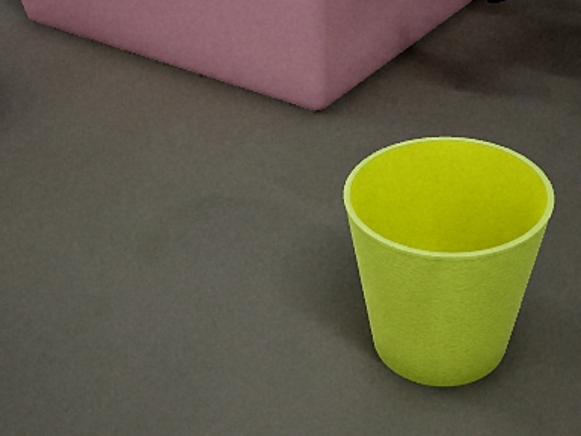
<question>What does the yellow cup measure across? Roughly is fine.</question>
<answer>It measures about 7 centimetres.</answer>
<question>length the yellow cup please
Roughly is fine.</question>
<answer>around 10 centimetres</answer>
